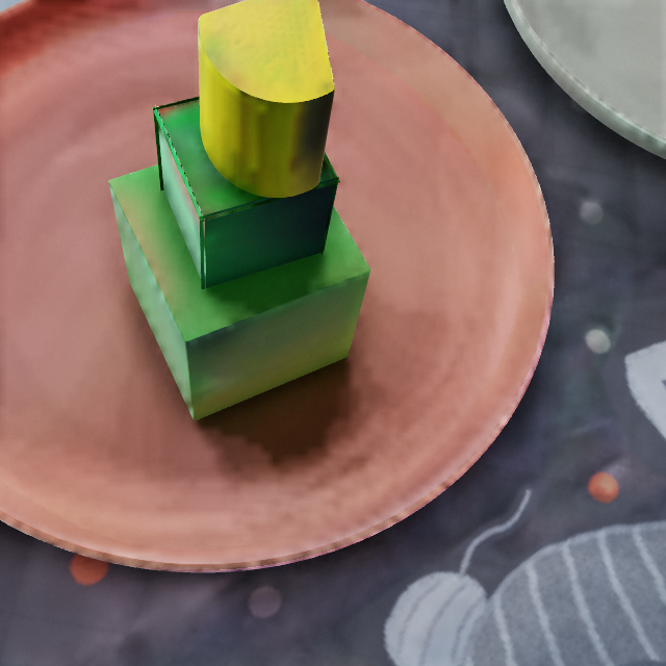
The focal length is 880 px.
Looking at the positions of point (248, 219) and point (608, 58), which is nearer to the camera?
point (248, 219)

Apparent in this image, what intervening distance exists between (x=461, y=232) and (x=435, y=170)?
0.081 feet

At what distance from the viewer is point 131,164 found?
28.3 centimetres

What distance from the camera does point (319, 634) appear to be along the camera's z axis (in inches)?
8.95

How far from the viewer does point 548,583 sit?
242mm

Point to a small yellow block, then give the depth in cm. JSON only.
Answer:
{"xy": [252, 52], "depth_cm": 16.5}

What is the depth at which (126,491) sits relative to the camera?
23.5 centimetres

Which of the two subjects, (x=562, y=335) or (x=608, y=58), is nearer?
(x=562, y=335)

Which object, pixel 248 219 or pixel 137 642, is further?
pixel 137 642

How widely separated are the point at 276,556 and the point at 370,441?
0.05 m

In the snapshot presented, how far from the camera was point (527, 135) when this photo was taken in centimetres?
30.9

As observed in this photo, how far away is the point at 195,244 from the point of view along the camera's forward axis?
0.20 m

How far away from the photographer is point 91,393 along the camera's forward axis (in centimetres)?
24.9

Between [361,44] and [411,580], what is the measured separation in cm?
17.6

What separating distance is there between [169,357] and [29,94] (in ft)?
0.35

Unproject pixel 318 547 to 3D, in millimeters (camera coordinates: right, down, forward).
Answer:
(-3, 52, 214)

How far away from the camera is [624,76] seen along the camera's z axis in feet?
1.07

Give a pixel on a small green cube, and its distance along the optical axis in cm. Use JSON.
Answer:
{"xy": [201, 210], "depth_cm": 18.4}

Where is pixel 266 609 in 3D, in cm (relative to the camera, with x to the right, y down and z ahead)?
(-1.7, 7.1, 22.9)
